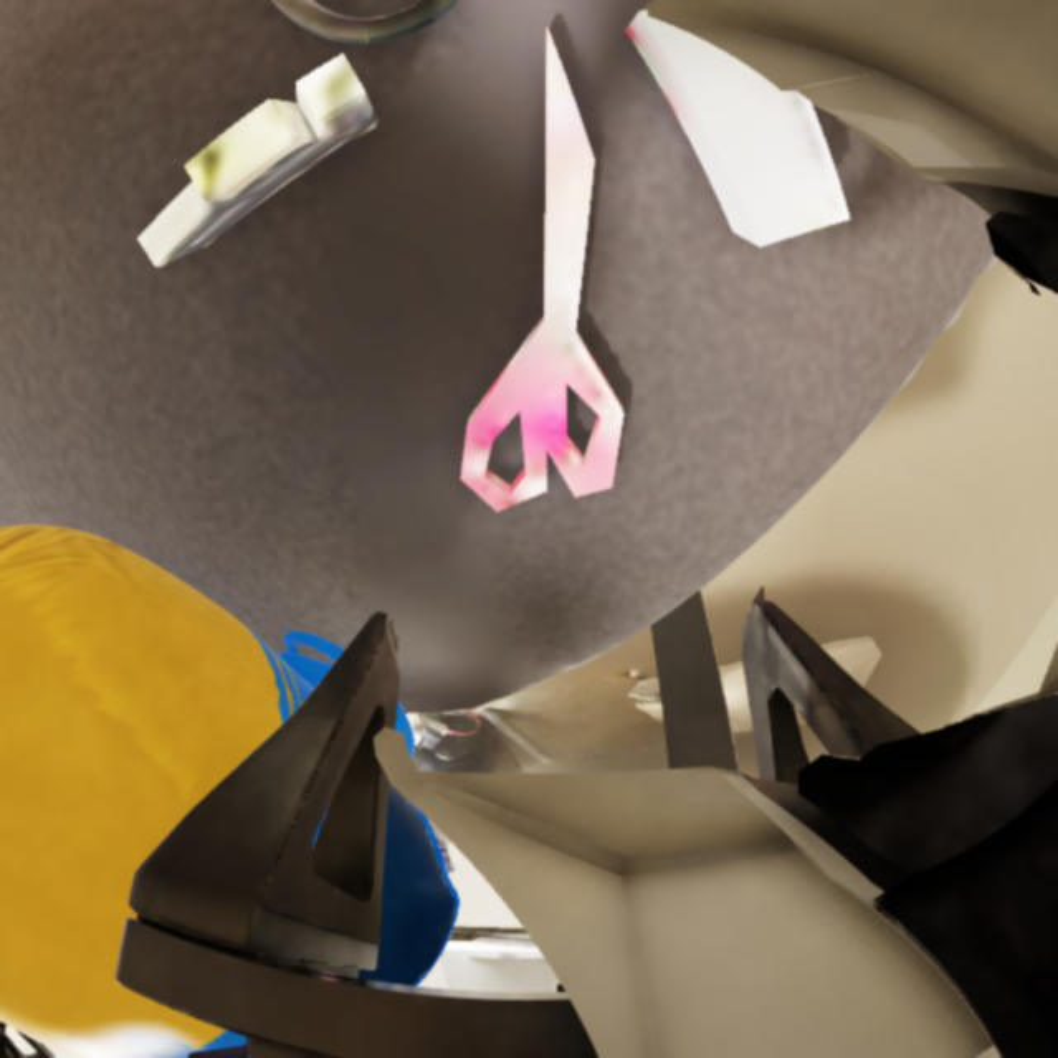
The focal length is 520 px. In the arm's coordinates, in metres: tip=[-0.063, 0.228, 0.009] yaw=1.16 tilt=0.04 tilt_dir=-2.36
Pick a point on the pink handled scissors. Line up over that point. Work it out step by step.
Pink handled scissors: at (557, 343)
Where the gripper would land: (567, 423)
Error right in the picture ≈ -0.005 m
Error up in the picture ≈ 0.033 m
Picture right, in the arm's axes = (cos(yaw), sin(yaw)) = (cos(1.16), sin(1.16)) = (0.399, 0.917)
Picture up, in the arm's axes = (-sin(yaw), cos(yaw)) = (-0.917, 0.399)
Move = error right × picture right + error up × picture up = -0.005 × (0.399, 0.917) + 0.033 × (-0.917, 0.399) = (-0.032, 0.009) m
Target = tip + move = (-0.063, 0.228) + (-0.032, 0.009) = (-0.095, 0.237) m
Distance to move = √((-0.032)² + 0.009²) = 0.033 m
Lined up before the move (within 0.02 m)? 0.033 ≥ 0.02, so no
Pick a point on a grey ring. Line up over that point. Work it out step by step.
Grey ring: at (352, 30)
Where the gripper would land: (567, 423)
Error right in the picture ≈ -0.059 m
Error up in the picture ≈ 0.129 m
Picture right, in the arm's axes = (cos(yaw), sin(yaw)) = (cos(1.16), sin(1.16)) = (0.399, 0.917)
Picture up, in the arm's axes = (-sin(yaw), cos(yaw)) = (-0.917, 0.399)
Move = error right × picture right + error up × picture up = -0.059 × (0.399, 0.917) + 0.129 × (-0.917, 0.399) = (-0.142, -0.003) m
Target = tip + move = (-0.063, 0.228) + (-0.142, -0.003) = (-0.205, 0.225) m
Distance to move = √((-0.142)² + (-0.003)²) = 0.142 m
Lined up before the move (within 0.02 m)? 0.142 ≥ 0.02, so no
